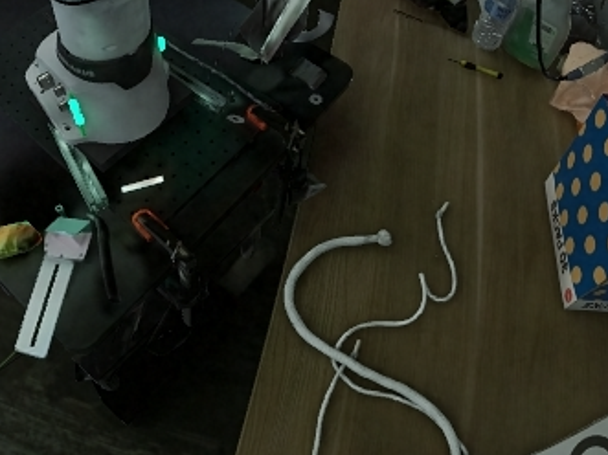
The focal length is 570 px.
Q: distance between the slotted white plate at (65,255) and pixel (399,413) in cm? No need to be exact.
47 centimetres
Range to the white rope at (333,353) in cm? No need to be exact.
74 centimetres
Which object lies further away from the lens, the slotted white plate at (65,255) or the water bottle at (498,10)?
The water bottle
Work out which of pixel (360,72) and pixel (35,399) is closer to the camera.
Pixel (360,72)
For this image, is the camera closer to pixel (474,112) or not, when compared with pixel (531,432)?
No
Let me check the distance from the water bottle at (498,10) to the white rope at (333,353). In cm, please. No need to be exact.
71 centimetres
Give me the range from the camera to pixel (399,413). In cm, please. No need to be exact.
73 centimetres
